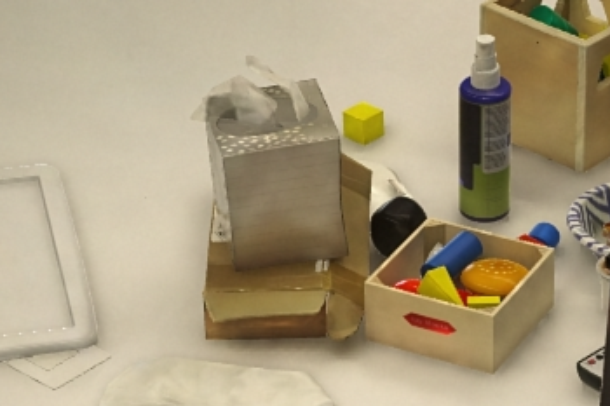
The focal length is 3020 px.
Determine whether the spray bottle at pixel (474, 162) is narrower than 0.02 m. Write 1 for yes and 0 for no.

0

